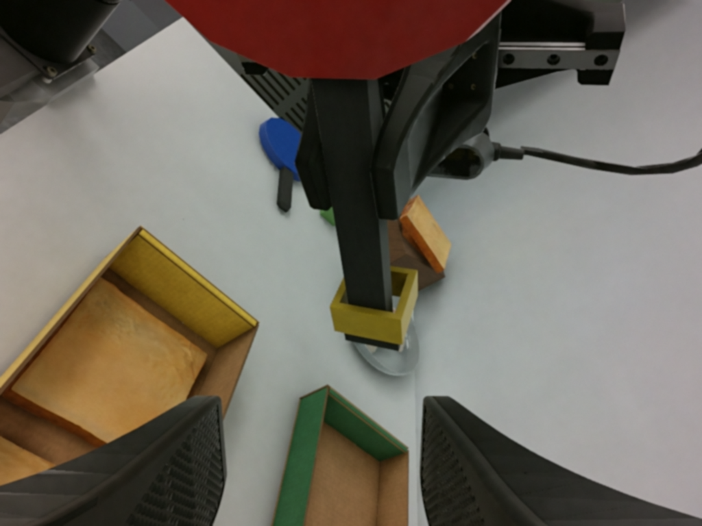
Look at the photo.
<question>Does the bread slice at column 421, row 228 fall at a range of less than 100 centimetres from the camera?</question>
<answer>Yes</answer>
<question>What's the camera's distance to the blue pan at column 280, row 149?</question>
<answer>71.9 centimetres</answer>
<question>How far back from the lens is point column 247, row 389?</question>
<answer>47.0 centimetres</answer>
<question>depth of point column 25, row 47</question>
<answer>41.4 centimetres</answer>
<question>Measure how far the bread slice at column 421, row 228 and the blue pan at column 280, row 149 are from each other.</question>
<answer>26.4 centimetres</answer>
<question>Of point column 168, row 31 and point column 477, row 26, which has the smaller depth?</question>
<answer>Point column 477, row 26</answer>
